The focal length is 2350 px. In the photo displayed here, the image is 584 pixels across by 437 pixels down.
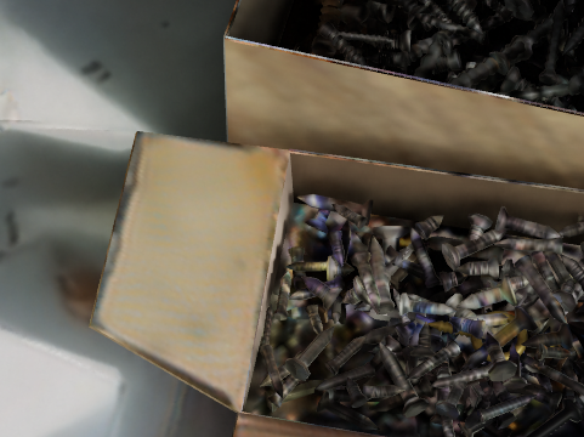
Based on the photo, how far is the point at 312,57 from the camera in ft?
1.523

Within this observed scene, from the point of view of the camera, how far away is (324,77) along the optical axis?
0.469 m

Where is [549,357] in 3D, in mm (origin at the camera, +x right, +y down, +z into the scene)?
(52, 28, 470)

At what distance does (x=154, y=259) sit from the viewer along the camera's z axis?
0.457 m

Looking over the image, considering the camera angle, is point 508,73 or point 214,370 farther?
point 508,73

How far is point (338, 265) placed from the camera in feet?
1.568

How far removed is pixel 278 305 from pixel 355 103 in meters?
0.044

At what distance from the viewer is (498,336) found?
0.472 meters

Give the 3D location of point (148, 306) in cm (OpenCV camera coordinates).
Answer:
(-2.8, 1.7, 45.3)

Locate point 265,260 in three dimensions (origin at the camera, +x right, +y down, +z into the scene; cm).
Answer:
(-0.5, 0.8, 47.2)

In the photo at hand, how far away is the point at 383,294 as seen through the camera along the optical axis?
0.474 metres

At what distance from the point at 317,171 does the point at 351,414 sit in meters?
0.053

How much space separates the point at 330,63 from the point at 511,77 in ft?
0.165

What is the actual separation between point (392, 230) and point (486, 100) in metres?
0.038

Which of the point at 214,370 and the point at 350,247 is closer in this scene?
the point at 214,370

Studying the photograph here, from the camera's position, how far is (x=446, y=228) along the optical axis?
1.616ft

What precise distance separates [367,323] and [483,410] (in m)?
0.035

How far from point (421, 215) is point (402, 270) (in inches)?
0.69

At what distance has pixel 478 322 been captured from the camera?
0.469 m

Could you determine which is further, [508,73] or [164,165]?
[508,73]

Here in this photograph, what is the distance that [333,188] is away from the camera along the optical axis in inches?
19.41
